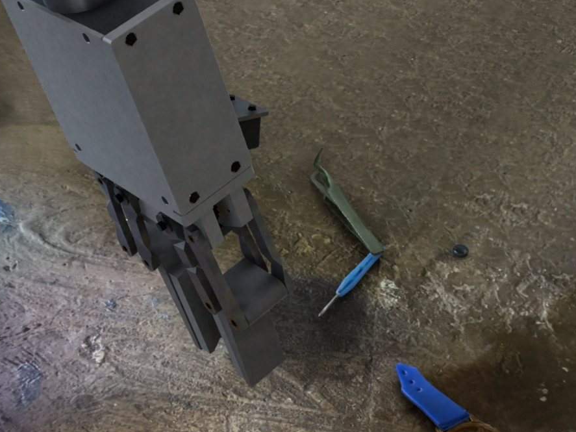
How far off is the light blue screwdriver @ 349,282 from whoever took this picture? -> Approx. 75.2cm
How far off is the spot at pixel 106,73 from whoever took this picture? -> Approx. 46.0cm
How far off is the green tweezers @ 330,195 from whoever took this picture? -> Approx. 81.3cm
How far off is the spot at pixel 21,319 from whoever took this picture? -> Approx. 73.2cm
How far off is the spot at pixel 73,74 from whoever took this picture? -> Approx. 48.9cm
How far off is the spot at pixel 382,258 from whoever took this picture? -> Approx. 78.2cm
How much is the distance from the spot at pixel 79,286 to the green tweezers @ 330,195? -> Approx. 18.1cm
